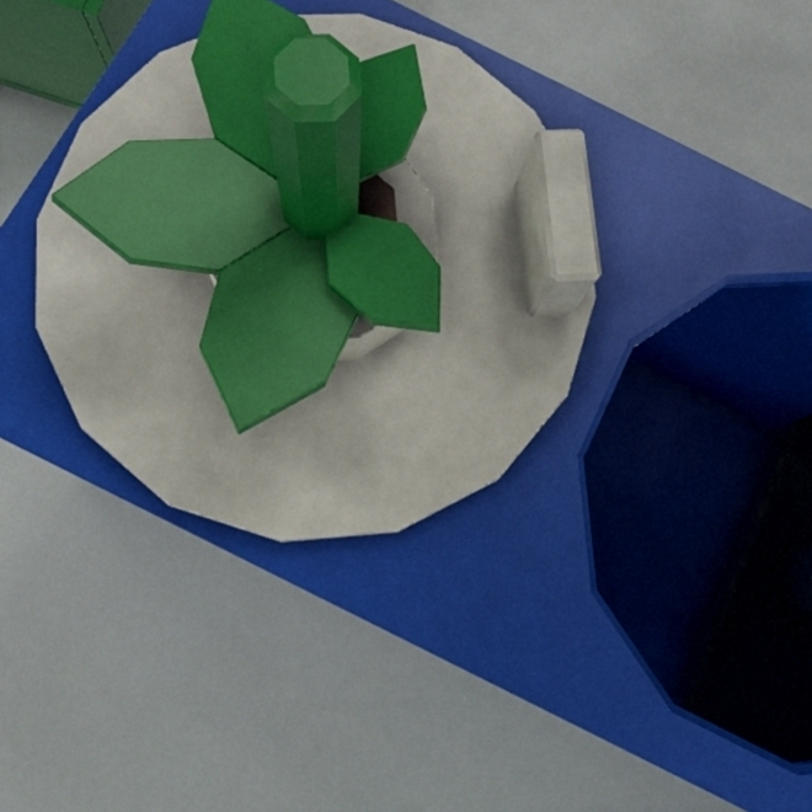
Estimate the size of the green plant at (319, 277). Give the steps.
Real span ≈ 9.7 cm
Edges: (51, 188), (576, 363)
Span in the image = √((576 − 51)² + (363 − 188)²) = 553 px
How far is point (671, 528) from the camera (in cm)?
31.9
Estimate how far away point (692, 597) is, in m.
0.32
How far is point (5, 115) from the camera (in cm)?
33.3
